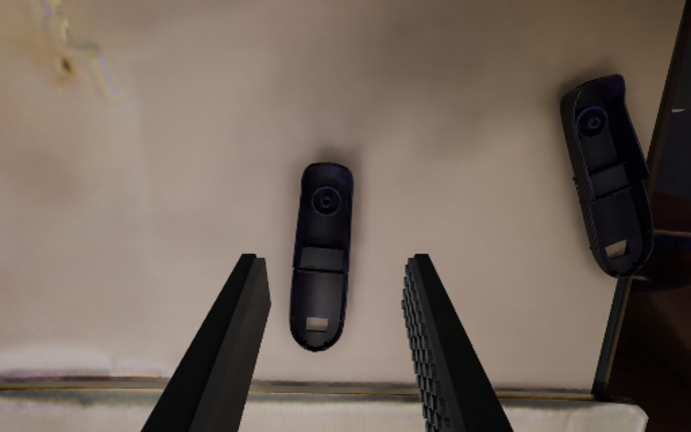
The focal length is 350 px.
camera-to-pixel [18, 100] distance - 16.4 centimetres
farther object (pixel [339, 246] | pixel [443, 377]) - Pixel [339, 246]
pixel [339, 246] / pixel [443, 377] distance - 11.1 centimetres
